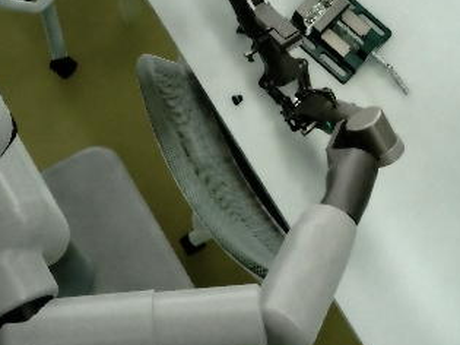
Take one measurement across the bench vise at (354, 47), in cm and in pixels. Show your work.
True size ≈ 13.8 cm
Opposite edges: (331, 75), (379, 20)
Apparent size = √((379 − 331)² + (75 − 20)²) = 73 px
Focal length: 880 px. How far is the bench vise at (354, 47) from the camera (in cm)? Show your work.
Distance = focal length × true size ÷ apparent size = 880 × 13.8 ÷ 73 = 166.4 cm
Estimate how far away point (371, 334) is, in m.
1.474
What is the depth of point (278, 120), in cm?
154.1
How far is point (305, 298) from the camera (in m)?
1.046
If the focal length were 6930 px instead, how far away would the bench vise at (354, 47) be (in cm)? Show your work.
Distance = focal length × true size ÷ apparent size = 6930 × 13.8 ÷ 73 = 1310.1 cm
